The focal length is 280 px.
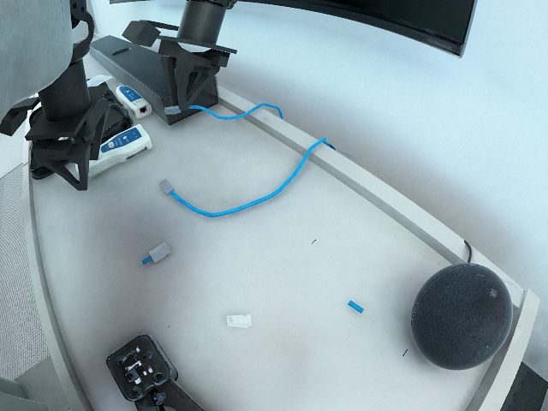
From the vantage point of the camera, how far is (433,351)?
0.577 feet

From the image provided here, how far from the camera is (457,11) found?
0.204m

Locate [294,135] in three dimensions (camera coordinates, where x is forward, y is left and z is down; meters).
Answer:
(0.411, -0.032, -0.105)

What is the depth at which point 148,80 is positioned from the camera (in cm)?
47.6

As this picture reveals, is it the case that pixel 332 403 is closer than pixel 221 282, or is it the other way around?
pixel 332 403

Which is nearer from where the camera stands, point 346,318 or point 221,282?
point 346,318

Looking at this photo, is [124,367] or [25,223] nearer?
[124,367]

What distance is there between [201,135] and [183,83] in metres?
0.117

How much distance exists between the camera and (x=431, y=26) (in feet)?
0.783

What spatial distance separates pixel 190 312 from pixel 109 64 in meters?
0.778

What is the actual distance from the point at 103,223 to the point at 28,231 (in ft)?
0.427

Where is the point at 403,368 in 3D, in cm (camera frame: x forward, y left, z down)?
(20.7, -11.9, 15.0)

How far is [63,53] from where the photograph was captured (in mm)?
121

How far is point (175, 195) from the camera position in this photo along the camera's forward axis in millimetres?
341

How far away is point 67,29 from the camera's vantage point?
124 millimetres

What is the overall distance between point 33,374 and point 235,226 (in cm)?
67.2

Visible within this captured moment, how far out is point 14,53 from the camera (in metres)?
0.064
